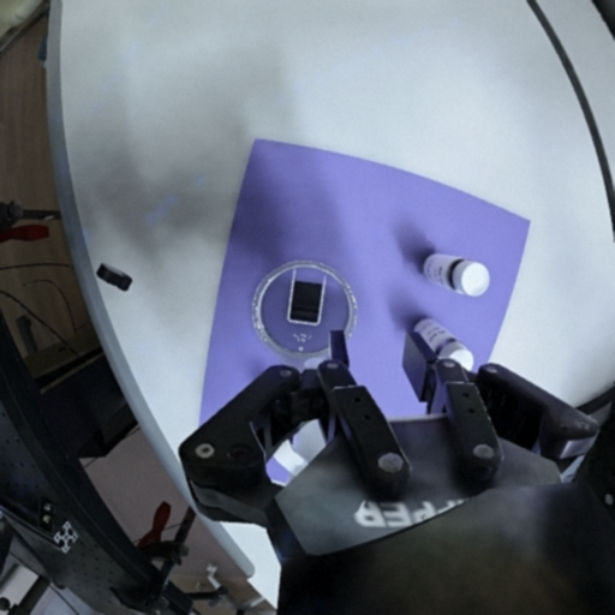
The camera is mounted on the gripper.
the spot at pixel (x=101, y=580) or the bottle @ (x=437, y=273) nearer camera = bottle @ (x=437, y=273)
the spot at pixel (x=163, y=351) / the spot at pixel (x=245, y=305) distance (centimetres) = 9.9
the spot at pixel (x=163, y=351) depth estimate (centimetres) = 28.3
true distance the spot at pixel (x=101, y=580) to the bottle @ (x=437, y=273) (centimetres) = 56.6
